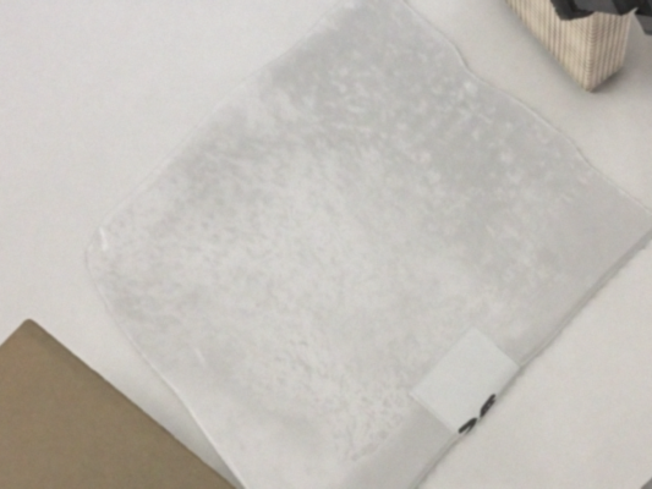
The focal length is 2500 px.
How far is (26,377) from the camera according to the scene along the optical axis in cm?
118.2

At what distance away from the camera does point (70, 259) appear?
1.332 metres

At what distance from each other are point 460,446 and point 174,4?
1.009ft

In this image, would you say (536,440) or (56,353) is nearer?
(56,353)

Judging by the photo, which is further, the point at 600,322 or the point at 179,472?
the point at 600,322

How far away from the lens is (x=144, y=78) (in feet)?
4.508

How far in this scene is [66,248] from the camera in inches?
52.54

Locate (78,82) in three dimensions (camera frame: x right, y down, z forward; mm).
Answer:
(-136, -89, 1376)

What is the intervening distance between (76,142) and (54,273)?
78 mm

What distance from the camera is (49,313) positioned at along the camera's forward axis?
131.9 cm

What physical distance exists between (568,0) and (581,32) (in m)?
0.110

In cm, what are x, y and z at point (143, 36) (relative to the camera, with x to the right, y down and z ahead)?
(-10.1, -11.6, 138.6)

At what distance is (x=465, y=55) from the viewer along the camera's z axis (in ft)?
4.478

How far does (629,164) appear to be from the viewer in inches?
52.35

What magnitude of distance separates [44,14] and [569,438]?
1.258ft

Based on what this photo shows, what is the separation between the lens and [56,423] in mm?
1171

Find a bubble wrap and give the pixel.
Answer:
(355,229)

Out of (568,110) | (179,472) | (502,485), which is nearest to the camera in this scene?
(179,472)
